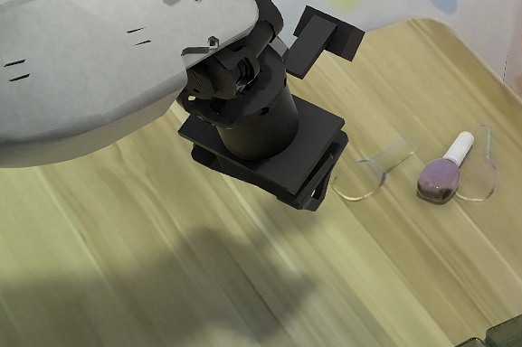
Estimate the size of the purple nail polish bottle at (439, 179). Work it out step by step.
Real span ~ 3.3 cm
Edges: (421, 170), (455, 187)
Apparent span = sqrt((455 - 421)**2 + (187 - 170)**2) = 38 px
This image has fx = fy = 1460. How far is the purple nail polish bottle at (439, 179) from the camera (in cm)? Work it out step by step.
Distance = focal length * real span / apparent span = 1460 * 3.3 / 38 = 126.8 cm
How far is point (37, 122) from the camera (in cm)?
85.0
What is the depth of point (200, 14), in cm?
88.5
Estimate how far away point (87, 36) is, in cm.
86.5
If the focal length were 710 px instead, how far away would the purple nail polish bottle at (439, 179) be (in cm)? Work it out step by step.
Distance = focal length * real span / apparent span = 710 * 3.3 / 38 = 61.7 cm
